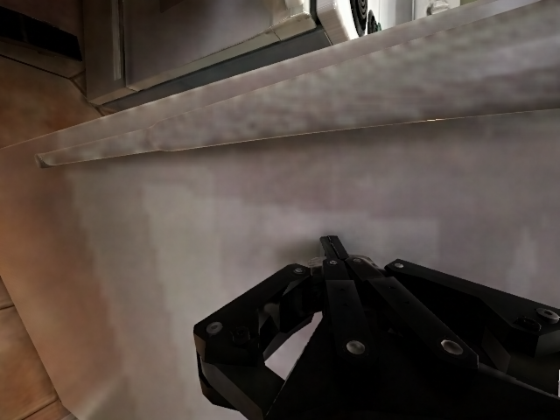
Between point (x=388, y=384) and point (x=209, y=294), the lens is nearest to point (x=388, y=384).
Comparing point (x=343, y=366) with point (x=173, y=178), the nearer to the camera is point (x=343, y=366).
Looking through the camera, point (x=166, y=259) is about 26.8 cm away.
